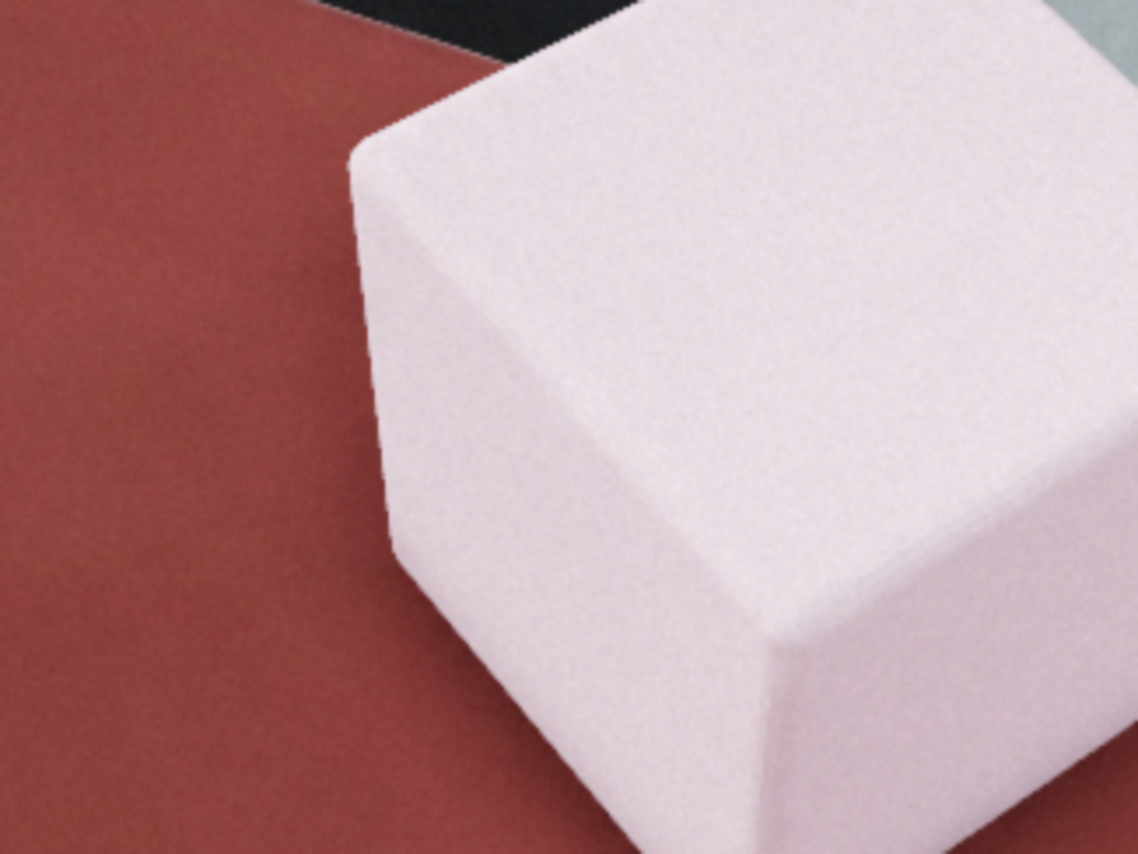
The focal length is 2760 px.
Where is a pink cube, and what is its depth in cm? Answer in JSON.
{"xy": [901, 355], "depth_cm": 18.1}
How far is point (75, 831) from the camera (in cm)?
21.2
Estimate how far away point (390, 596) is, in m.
0.226
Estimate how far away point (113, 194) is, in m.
0.247
